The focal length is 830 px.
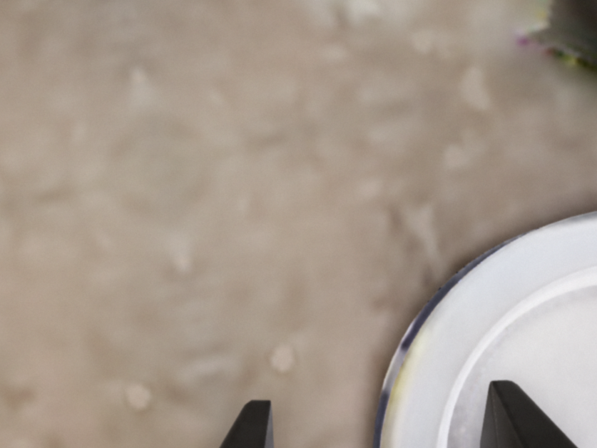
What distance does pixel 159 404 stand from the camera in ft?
0.44

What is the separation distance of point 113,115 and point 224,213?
0.03 m

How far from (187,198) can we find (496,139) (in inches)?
2.04

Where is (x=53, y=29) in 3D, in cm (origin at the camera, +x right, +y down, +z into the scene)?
(-4.1, -3.3, 13.9)

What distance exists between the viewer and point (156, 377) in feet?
0.44

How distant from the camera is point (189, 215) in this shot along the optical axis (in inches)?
5.34

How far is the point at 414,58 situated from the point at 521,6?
2.0cm

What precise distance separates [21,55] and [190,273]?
0.152ft

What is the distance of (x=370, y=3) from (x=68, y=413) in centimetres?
8.3

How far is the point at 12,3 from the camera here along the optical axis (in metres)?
0.14

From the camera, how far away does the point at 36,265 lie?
136 millimetres

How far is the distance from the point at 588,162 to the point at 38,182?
3.56 inches

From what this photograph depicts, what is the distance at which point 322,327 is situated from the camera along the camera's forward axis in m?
0.13

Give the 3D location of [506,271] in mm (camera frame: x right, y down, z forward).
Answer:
(30, 7, 117)

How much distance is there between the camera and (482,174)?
0.14 metres

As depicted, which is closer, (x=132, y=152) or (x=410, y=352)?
(x=410, y=352)

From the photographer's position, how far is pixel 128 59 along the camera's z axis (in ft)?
0.45

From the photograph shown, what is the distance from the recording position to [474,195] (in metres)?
0.14

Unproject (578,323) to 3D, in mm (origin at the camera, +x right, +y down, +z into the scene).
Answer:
(43, 15, 127)
